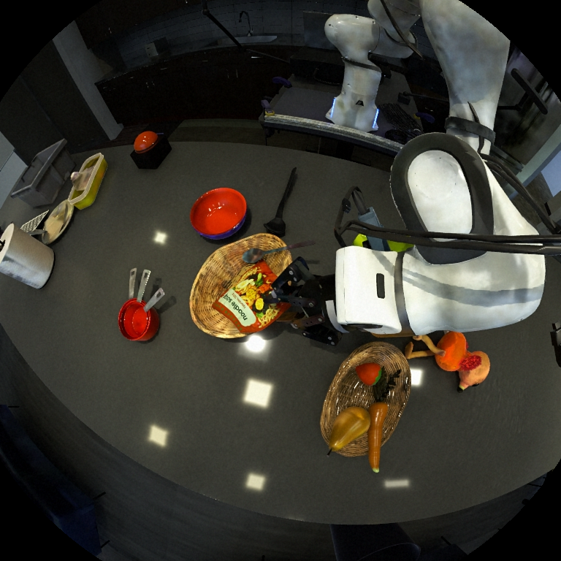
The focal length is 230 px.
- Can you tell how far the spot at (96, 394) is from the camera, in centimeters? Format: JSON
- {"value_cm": 40.1}
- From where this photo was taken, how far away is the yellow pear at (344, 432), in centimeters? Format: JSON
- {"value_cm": 31.8}
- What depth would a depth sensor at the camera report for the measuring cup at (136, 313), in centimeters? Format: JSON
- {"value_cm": 45.7}
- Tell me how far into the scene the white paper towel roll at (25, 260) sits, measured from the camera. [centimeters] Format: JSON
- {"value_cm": 39.0}
